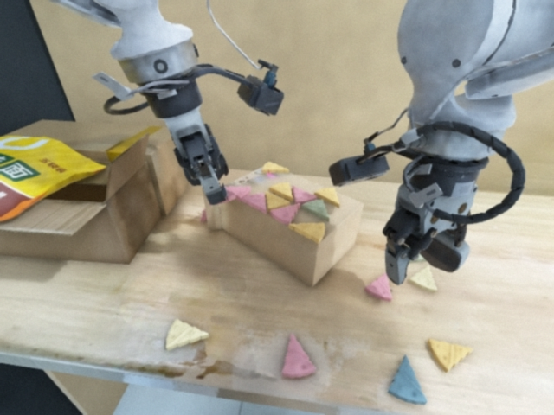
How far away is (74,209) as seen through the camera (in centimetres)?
37.6

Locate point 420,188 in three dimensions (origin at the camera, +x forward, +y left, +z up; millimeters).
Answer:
(273, -136, 18)

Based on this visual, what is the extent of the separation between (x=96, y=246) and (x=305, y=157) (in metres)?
0.464

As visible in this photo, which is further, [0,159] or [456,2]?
[0,159]

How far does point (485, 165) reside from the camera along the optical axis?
24.7 cm

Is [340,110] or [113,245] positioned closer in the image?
[113,245]

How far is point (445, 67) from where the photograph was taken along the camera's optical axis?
20.2 centimetres

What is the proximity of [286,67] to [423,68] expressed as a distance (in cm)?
42.1

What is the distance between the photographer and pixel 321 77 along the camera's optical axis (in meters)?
0.586

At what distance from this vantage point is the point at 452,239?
0.317 m

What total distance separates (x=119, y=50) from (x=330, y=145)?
0.485m

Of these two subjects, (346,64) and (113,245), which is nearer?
(113,245)

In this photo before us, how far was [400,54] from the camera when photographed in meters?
0.234

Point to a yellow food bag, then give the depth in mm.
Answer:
(19, 172), 386 mm

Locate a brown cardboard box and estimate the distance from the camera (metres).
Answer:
(260,233), 0.459 metres

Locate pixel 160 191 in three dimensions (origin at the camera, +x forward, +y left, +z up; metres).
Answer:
(0.532, 0.215, 0.030)

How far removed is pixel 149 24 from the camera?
24.5 cm

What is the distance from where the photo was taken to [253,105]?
1.119 ft

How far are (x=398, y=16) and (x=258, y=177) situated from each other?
0.380 meters
